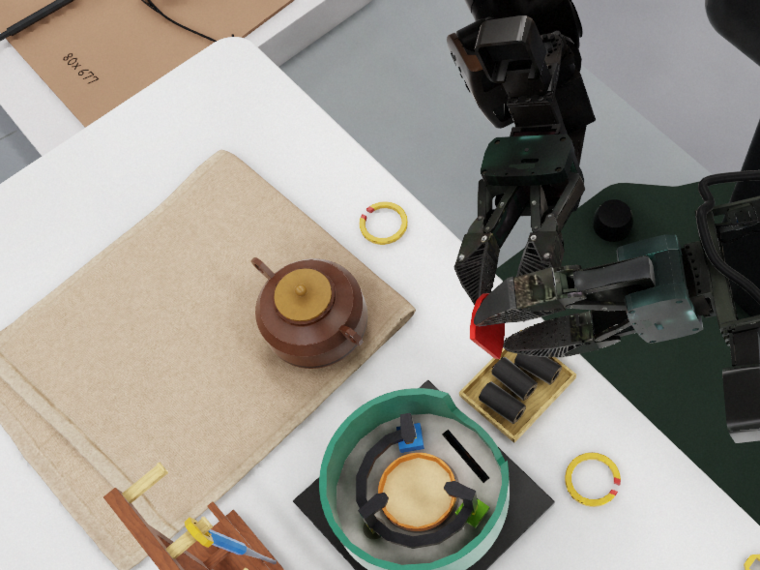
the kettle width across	4.6 in.
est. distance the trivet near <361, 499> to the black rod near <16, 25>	69.7 in.
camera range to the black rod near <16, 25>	84.0 in.
